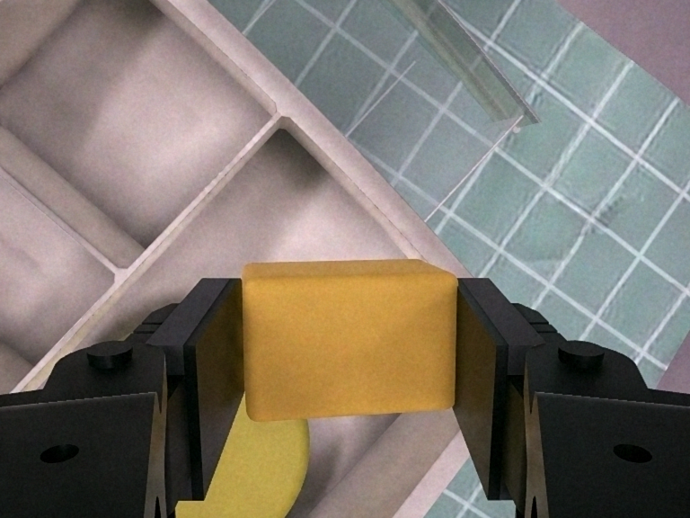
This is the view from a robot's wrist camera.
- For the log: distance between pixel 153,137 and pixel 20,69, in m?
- 0.037 m
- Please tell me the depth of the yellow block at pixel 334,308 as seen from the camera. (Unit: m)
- 0.104 m
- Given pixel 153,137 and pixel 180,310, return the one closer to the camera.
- pixel 180,310
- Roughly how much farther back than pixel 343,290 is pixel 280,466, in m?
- 0.066 m
